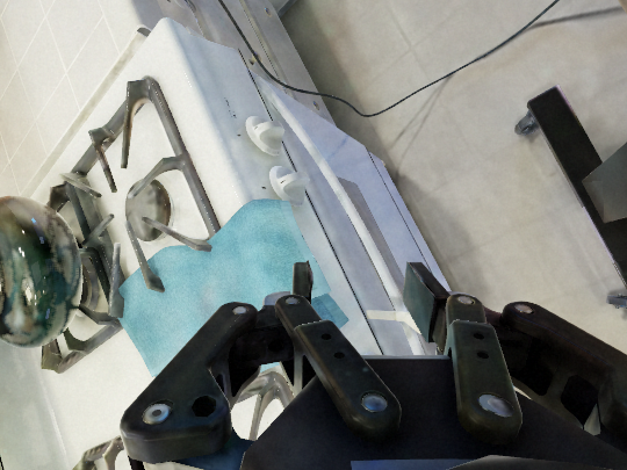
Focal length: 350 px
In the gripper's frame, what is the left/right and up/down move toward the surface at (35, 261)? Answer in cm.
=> Left 35.6 cm, then down 9.3 cm.
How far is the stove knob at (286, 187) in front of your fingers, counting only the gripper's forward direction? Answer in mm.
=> 265 mm.
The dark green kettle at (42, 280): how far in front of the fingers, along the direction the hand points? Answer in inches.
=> 9.5 in.
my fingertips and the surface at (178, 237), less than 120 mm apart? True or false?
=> False.
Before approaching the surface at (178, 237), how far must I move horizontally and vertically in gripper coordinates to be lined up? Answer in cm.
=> Left 16.6 cm, then down 5.4 cm.
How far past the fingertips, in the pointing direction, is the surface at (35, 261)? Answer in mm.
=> 249 mm.
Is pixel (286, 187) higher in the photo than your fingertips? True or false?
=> True.
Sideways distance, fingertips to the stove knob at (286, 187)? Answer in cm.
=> Left 4.2 cm.
